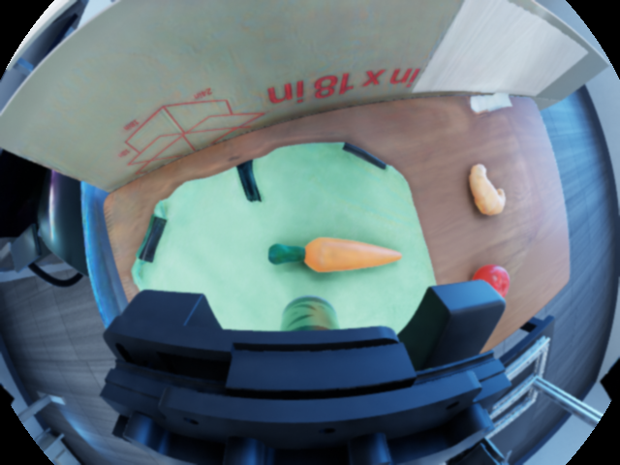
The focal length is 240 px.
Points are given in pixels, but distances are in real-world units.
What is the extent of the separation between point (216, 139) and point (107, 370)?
1.55 metres

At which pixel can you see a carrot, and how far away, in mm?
(318,256), 186 mm

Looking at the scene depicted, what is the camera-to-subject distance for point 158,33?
7.9cm

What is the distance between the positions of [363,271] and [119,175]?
10.62 inches

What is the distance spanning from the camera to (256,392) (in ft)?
0.10

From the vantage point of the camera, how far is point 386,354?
0.03 metres

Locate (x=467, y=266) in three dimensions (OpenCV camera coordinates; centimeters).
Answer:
(17.9, 3.9, 22.8)

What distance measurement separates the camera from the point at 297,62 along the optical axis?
0.14 meters

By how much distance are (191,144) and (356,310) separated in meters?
0.23

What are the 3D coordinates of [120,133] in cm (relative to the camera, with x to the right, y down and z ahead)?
(-15.3, -8.0, 13.8)

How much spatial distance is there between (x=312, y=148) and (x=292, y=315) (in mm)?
146

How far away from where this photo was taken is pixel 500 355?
100.2 centimetres

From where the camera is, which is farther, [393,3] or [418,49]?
[418,49]

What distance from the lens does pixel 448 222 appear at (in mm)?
225

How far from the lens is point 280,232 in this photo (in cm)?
21.3

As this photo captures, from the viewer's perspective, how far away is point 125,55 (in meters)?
0.08

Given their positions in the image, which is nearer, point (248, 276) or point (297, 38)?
point (297, 38)

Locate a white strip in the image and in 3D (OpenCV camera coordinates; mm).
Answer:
(489,101), at (246, -180, 226)

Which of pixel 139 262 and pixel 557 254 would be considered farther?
pixel 557 254

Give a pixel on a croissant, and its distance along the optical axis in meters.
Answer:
(480, 181), 0.209 meters
